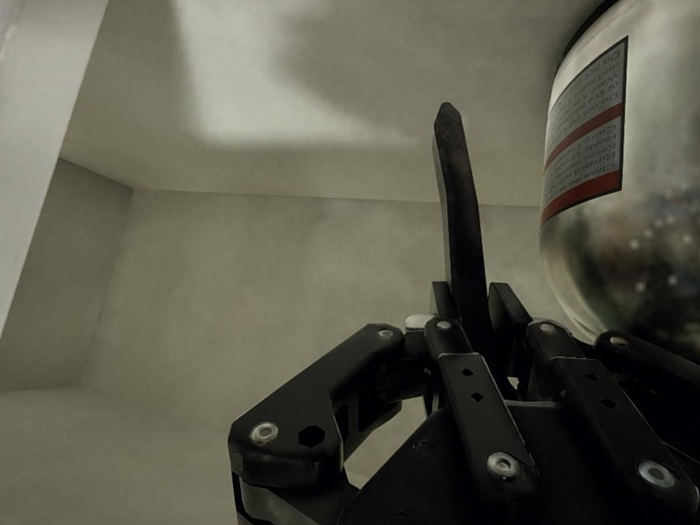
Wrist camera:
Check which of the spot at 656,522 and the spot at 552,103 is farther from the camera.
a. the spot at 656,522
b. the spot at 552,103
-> b. the spot at 552,103
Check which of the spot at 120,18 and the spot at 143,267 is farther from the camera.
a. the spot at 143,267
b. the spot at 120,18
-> a. the spot at 143,267
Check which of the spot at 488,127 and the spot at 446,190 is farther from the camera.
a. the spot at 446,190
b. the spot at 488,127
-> b. the spot at 488,127
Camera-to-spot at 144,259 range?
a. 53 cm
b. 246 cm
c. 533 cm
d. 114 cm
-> a. 53 cm
